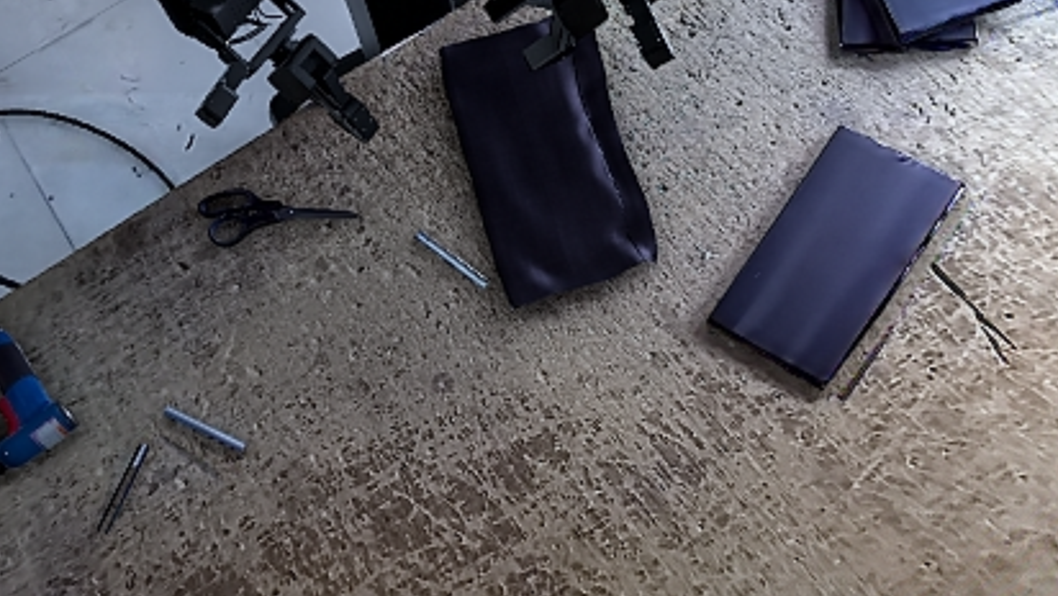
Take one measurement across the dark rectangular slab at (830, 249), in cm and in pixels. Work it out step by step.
Physical size: about 17.1 cm
Opposite edges: (778, 214), (895, 294)
Size in the image = sqrt((895 - 778)^2 + (294 - 214)^2) = 142 px
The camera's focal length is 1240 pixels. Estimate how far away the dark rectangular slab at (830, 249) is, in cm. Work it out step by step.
Distance = focal length * physical size / size in the image = 1240 * 17.1 / 142 = 149.3 cm
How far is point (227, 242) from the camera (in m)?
1.629
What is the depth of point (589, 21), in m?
1.370
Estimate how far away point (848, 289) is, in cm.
146.4
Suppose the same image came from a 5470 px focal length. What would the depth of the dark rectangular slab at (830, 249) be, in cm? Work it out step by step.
Distance = focal length * physical size / size in the image = 5470 * 17.1 / 142 = 658.7 cm
